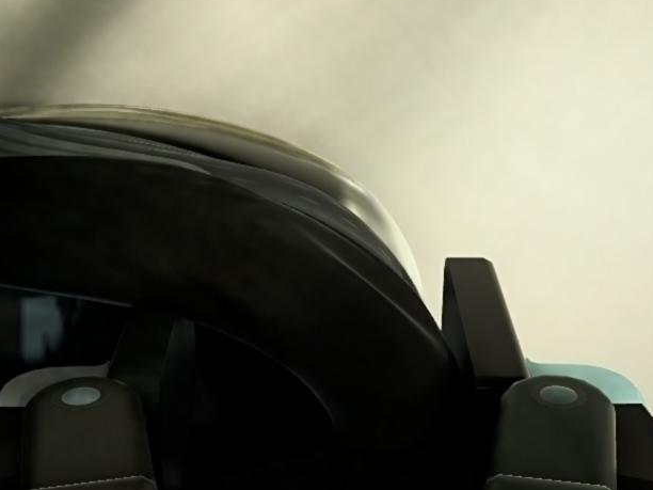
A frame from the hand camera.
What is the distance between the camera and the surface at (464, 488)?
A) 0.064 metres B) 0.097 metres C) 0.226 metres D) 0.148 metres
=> D
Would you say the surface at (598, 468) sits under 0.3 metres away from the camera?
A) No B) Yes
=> B
